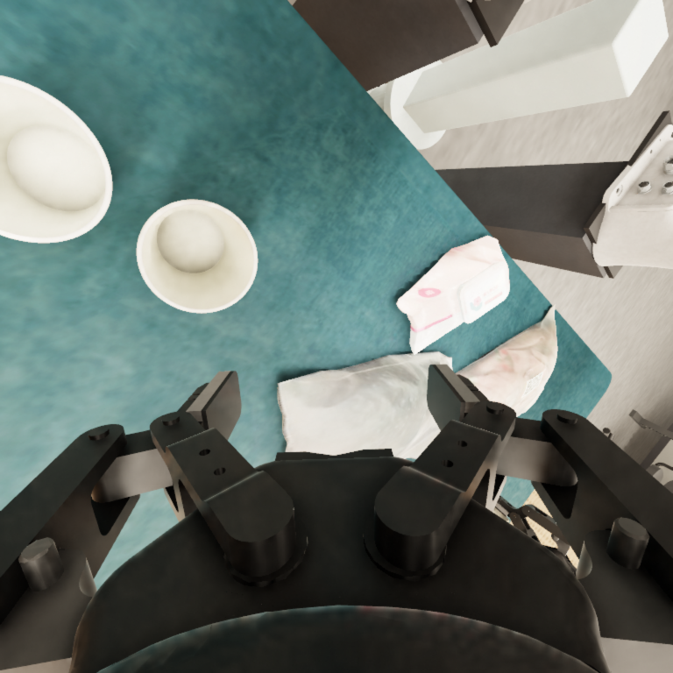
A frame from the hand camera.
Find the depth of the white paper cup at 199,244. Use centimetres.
27.7 cm, roughly.
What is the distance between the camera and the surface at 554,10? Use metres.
That's 1.157 m.
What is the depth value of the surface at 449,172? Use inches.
Approximately 33.2 in.
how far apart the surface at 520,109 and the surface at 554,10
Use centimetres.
Around 112.7 cm, point to point.
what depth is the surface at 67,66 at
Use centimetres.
It's about 20.8 cm away.
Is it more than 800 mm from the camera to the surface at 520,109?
No.
